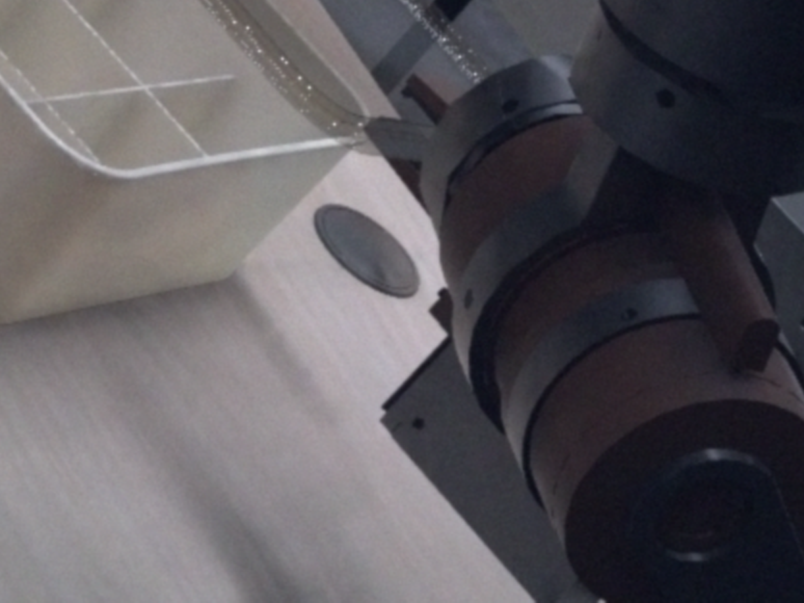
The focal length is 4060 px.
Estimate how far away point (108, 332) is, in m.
1.390
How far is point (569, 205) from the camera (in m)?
0.961
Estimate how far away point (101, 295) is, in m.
1.390
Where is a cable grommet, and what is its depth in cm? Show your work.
Position in the image: (367, 251)
Endpoints: (318, 208), (415, 292)
Apparent size = √((415 − 318)² + (292 − 208)²) = 128 px
Real size ≈ 4.9 cm
Distance from the camera = focal length × real size / apparent size = 4060 × 4.9 / 128 = 155.4 cm
